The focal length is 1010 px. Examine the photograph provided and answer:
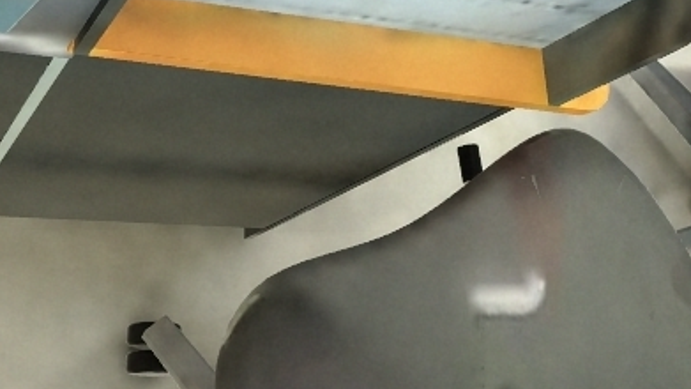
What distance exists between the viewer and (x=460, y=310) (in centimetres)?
76.8

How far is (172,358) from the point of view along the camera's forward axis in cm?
104.6

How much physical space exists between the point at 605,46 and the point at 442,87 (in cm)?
11.0

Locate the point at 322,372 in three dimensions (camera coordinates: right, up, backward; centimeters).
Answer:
(-1.6, -12.1, -69.9)

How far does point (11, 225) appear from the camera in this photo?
3.593ft

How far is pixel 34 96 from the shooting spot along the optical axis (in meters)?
0.684

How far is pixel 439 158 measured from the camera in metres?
1.386

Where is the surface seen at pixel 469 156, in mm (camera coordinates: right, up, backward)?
(112, 35, -925)

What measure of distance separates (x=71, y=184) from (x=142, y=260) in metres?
0.245

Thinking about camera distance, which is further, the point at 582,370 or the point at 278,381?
the point at 582,370

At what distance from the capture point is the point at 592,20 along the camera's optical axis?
2.255 feet

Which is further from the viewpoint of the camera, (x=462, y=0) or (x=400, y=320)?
(x=400, y=320)

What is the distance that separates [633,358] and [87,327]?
582 mm

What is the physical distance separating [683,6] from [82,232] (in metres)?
0.732

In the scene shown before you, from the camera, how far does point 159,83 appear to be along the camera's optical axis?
2.232ft

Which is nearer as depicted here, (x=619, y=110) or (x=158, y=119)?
(x=158, y=119)

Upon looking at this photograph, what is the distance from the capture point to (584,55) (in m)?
0.695
